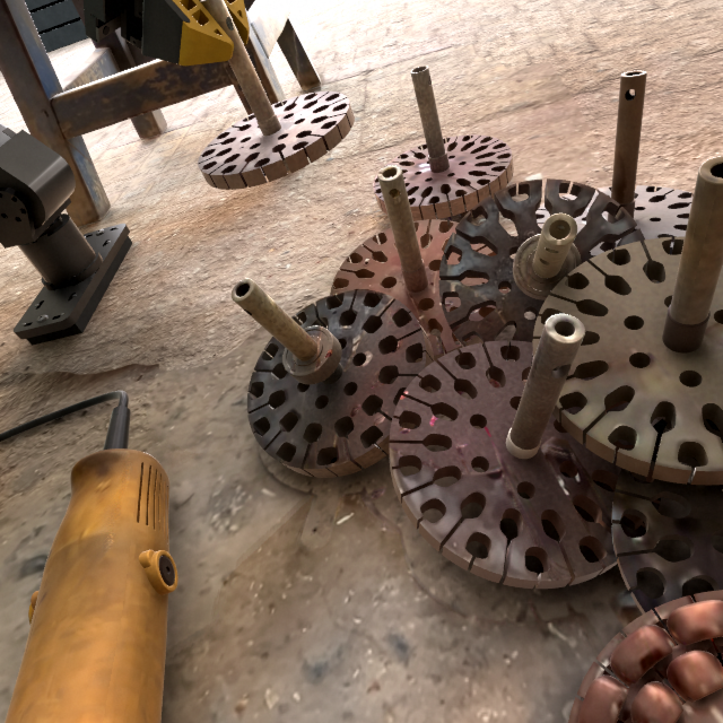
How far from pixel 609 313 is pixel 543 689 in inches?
7.23

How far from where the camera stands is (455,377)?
1.128ft

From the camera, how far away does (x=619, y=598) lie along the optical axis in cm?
27.9

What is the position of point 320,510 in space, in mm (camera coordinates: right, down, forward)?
(-26, 93, 365)

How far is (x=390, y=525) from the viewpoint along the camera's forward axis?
342 millimetres

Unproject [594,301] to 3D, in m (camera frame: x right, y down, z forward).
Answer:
(0.125, -0.032, 0.313)

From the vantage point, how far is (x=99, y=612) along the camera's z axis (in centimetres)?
28.4

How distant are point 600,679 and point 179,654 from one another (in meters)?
0.218

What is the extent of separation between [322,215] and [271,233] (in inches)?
2.40

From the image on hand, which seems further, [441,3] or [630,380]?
[441,3]

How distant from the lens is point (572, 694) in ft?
0.841

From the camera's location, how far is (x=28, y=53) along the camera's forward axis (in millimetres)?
713

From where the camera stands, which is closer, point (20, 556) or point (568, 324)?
point (568, 324)

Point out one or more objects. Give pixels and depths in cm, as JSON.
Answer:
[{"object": "dark grey bare stator", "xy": [543, 255], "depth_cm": 30.3}, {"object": "black bare stator", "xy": [323, 363], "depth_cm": 36.4}, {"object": "yellow angle grinder", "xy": [115, 557], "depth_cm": 31.0}]

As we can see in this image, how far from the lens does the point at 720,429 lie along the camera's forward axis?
0.881 feet

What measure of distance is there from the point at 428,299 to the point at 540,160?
264 millimetres

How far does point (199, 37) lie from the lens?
42.2 centimetres

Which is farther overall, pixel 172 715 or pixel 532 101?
pixel 532 101
